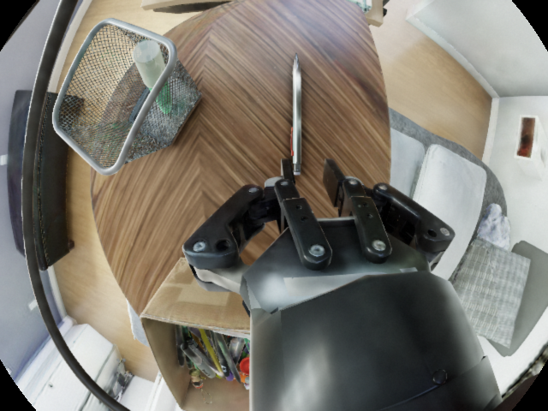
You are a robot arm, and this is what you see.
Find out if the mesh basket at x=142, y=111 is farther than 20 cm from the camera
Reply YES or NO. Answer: NO
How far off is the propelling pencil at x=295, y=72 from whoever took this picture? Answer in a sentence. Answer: The camera is 19.1 cm from the propelling pencil at x=295, y=72.
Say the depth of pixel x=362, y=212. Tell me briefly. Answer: 9.5 cm or so.
